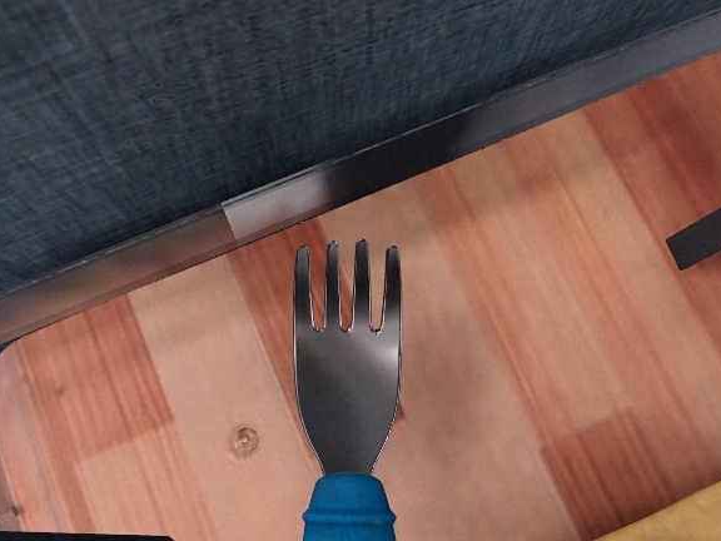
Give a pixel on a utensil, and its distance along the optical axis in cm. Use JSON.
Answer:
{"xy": [356, 401], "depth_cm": 16.2}

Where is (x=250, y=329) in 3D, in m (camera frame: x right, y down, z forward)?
(-0.032, 0.018, 0.218)

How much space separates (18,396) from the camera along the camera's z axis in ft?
0.691

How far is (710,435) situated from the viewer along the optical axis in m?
0.216

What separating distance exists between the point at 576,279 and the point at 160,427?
130mm

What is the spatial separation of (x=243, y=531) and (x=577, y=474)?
9.5 centimetres

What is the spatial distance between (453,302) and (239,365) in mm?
66

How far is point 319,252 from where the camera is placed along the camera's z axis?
0.738 feet

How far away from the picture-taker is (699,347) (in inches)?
8.74

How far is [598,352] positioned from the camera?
0.221 m

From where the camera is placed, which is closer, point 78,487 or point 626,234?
point 78,487

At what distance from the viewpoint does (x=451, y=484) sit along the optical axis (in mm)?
209

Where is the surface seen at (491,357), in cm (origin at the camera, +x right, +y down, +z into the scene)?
(3.8, 2.5, 21.9)

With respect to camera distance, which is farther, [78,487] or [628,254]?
[628,254]

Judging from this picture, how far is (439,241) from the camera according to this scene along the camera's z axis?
0.227m

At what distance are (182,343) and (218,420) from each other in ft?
0.082

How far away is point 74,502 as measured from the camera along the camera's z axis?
0.669ft
